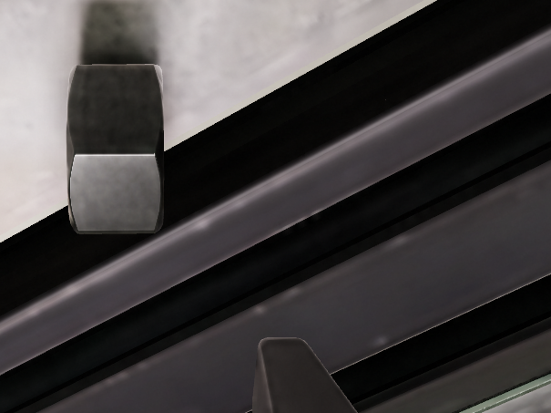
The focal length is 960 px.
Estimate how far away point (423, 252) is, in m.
0.14
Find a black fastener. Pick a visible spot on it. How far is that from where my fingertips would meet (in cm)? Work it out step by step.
Where the fingertips would meet: pixel (114, 374), depth: about 9.0 cm
Black fastener: pixel (97, 133), depth: about 11.1 cm
Ahead = object depth - fingertip depth = 11.1 - 9.0 = 2.1 cm
Right of the fingertips: about -0.3 cm
Down from the fingertips: about -2.2 cm
Straight-line distance = sqrt(ahead^2 + right^2 + down^2) = sqrt(2.1^2 + (-0.3)^2 + (-2.2)^2) = 3.1 cm
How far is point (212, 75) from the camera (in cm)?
12.8
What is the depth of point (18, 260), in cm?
17.0
